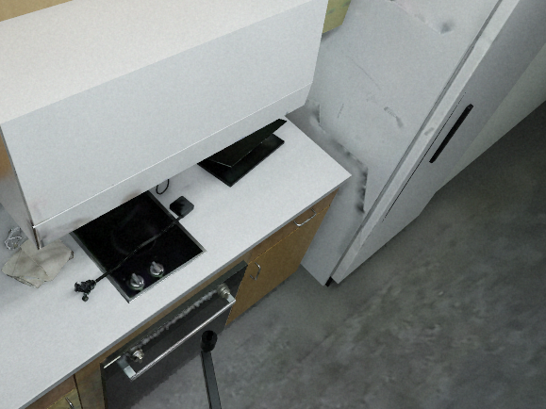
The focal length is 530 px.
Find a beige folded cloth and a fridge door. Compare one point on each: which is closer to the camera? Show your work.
Beige folded cloth: pixel (27, 260), depth: about 156.9 cm
Fridge door: pixel (446, 109), depth: about 173.9 cm
Compare the depths: 156.9 < 173.9
Closer to the camera: beige folded cloth
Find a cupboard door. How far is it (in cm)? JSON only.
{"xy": [255, 282], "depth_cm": 224.1}
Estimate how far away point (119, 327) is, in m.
1.520
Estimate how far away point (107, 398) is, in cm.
183.2
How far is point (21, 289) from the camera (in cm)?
152.5
